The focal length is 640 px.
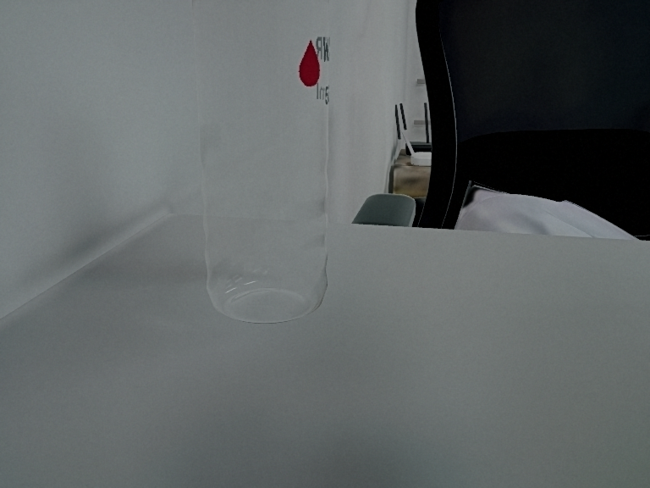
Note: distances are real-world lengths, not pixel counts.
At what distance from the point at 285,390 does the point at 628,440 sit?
0.132 metres

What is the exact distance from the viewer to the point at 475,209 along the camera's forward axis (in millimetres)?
1120

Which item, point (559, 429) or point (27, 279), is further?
point (27, 279)

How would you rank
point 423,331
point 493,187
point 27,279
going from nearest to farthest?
point 423,331 < point 27,279 < point 493,187

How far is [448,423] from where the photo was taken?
246 mm

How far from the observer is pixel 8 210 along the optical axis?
1.095ft

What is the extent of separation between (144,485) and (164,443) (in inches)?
0.89

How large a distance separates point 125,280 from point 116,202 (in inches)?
3.16

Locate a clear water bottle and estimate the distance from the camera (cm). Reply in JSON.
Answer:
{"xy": [283, 229], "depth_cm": 30.8}

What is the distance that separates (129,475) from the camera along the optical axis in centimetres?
21.6

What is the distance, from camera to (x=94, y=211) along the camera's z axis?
417mm

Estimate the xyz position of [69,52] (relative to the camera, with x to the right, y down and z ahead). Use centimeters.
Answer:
(-15.0, -11.2, 37.9)

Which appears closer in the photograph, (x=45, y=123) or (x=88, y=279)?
(x=45, y=123)

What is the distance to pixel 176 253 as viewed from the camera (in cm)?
43.3

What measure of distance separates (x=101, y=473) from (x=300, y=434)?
70 millimetres

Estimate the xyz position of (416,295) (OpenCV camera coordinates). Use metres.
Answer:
(0.052, 0.029, 0.367)

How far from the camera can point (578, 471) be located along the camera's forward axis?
220 mm

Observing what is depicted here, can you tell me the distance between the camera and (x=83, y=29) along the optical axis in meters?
0.391
